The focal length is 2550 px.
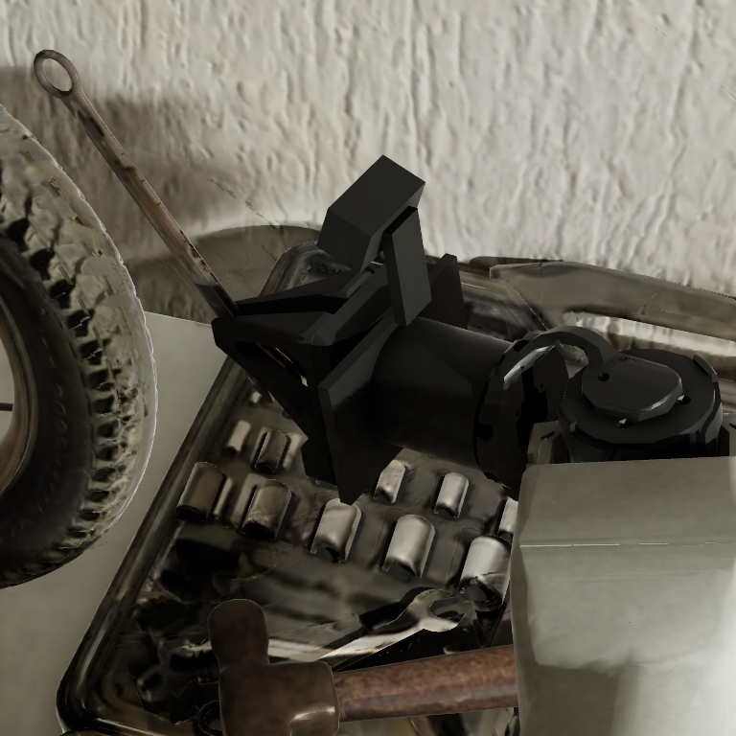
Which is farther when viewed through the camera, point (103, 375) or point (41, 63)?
point (41, 63)

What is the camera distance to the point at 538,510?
0.978 metres

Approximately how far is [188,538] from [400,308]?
0.783 ft

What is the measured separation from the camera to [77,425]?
1001 millimetres

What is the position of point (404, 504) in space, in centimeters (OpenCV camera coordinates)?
(1.9, 6.9, 128.2)

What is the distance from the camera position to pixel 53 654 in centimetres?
124.8

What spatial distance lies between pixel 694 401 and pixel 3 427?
1.492 ft

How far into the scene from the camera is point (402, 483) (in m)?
1.291

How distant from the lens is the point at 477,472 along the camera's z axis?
4.259 feet

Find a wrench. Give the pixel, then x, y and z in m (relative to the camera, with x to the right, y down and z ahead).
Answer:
(194, 264), at (-0.078, -0.047, 1.150)

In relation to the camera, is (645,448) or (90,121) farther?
(90,121)

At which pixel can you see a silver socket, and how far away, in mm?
(417,544), 1252 mm

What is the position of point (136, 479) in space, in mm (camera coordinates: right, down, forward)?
(-94, 45, 1037)

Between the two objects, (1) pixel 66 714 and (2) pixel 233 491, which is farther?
(2) pixel 233 491

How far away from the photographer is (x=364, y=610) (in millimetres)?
1242

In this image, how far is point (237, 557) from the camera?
1259 mm

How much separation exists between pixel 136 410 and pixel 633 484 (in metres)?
0.196

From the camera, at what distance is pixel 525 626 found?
3.059 ft

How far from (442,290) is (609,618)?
244mm
